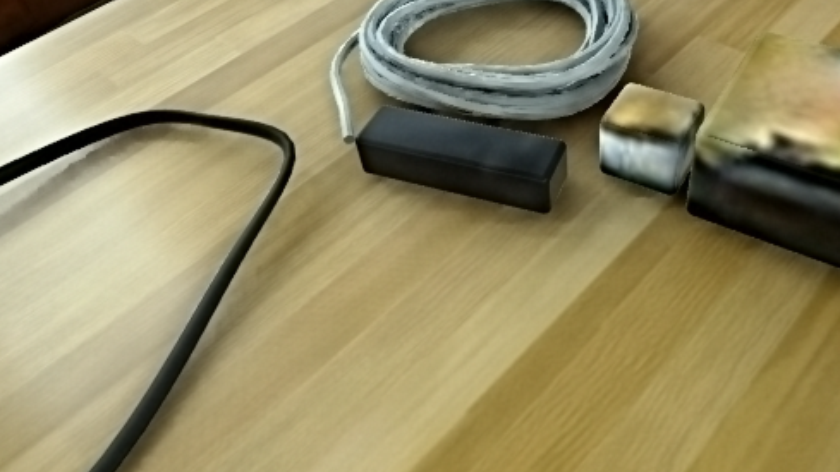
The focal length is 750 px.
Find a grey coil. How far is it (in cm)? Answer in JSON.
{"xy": [378, 48], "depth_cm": 35.3}
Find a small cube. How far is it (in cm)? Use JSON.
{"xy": [648, 151], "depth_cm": 29.1}
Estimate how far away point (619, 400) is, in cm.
24.3
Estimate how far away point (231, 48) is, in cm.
41.1
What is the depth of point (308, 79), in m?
0.384
